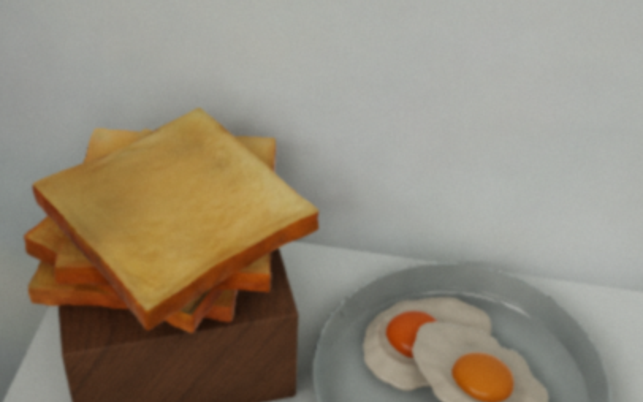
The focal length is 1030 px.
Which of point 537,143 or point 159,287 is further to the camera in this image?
point 537,143

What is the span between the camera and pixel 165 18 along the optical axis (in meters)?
0.621

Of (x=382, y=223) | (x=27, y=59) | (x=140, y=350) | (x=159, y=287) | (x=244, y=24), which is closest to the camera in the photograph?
(x=159, y=287)

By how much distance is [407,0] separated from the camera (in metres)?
0.583

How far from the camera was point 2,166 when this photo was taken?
73.6 cm

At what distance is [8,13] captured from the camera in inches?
25.16

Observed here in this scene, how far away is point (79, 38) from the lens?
64.3cm

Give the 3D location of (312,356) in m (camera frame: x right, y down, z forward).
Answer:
(-0.005, 0.100, 0.666)

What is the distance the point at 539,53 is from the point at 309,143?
0.163 m

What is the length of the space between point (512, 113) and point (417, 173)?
8.0 cm

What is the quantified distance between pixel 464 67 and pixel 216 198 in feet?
0.551

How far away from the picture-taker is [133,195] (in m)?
0.574

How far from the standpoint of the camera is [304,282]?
2.331 feet

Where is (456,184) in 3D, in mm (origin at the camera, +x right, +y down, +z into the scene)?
(89, -11, 674)

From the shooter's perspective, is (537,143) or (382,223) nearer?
(537,143)

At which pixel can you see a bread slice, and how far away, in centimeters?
(140, 231), 55.4 centimeters

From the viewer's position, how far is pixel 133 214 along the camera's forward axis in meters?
0.563

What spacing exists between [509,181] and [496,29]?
118 mm
